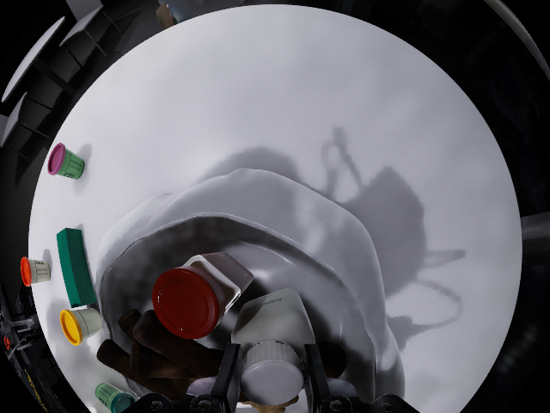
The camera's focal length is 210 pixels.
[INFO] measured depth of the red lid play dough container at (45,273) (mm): 199
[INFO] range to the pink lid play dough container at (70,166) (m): 0.209
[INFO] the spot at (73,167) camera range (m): 0.216
